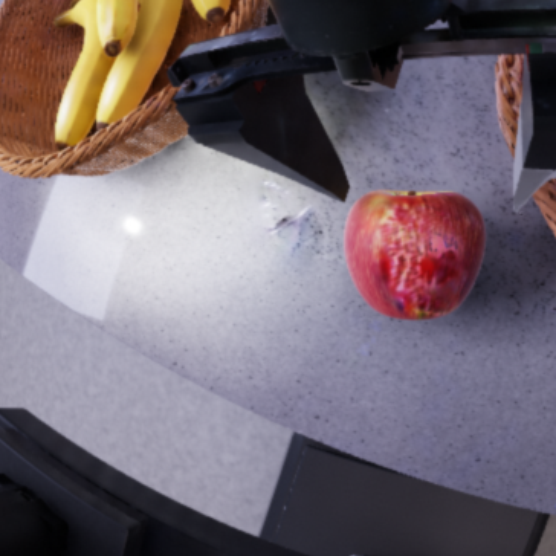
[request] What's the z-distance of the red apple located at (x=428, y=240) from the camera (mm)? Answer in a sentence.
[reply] I'd estimate 188mm.
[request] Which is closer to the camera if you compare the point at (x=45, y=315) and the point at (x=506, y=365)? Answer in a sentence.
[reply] That would be the point at (x=506, y=365).
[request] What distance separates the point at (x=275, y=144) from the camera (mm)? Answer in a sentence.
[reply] I'd say 169mm.
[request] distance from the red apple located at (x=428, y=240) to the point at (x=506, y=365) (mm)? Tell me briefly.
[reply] About 108mm apart.
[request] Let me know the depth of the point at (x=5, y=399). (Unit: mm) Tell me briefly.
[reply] 1299mm, roughly.
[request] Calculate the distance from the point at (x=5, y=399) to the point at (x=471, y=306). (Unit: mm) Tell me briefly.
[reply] Just about 1552mm.
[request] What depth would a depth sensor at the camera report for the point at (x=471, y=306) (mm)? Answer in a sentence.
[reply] It's 247mm away.
